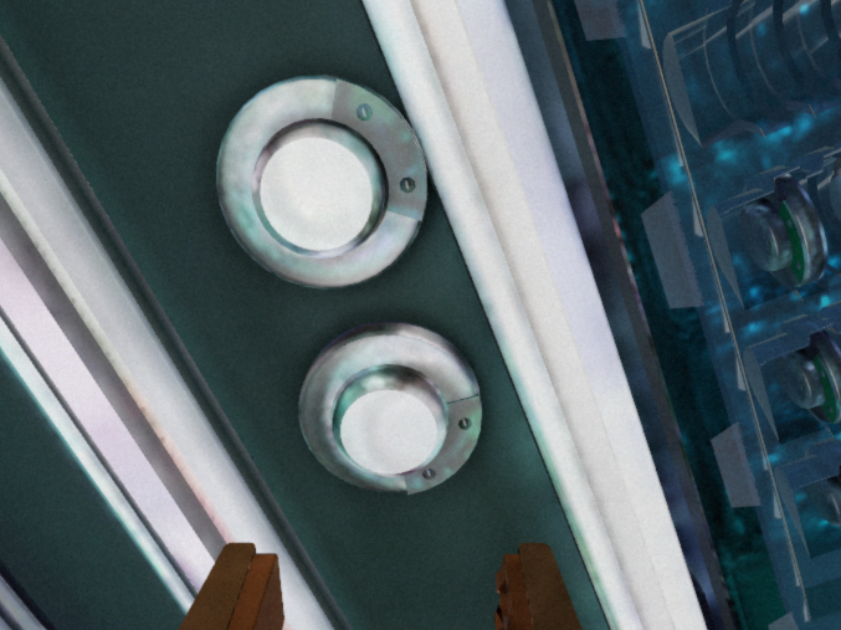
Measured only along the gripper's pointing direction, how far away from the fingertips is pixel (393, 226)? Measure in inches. 1.3 inches.
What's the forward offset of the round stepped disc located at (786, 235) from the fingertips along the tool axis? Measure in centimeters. 10.3 centimeters.
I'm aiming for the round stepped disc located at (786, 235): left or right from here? Right.
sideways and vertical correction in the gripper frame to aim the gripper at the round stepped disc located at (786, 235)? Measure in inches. 4.0 inches to the right, 1.0 inches up.
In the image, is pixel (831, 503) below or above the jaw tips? Above.
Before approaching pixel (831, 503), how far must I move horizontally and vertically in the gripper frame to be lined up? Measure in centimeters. 13.4 centimeters to the right, 6.2 centimeters down.
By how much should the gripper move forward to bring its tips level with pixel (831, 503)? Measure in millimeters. 105 millimeters.
